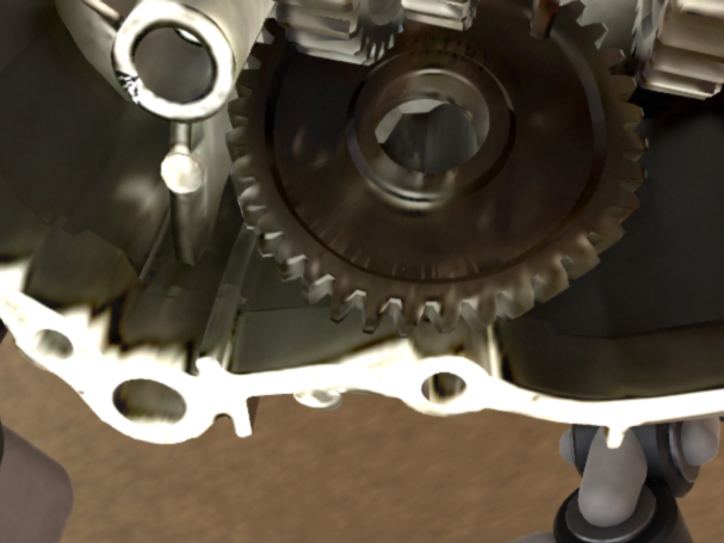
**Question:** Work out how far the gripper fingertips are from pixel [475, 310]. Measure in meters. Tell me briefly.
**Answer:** 0.044 m from the fingertips.

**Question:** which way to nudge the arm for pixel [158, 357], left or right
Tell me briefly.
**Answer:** Easy: left.

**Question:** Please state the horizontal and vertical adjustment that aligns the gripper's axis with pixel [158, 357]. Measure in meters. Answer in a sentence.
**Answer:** The gripper should go 0.034 m to the left and 0.022 m down.

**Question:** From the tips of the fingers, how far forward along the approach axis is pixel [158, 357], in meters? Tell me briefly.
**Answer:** Around 0.042 m to go.

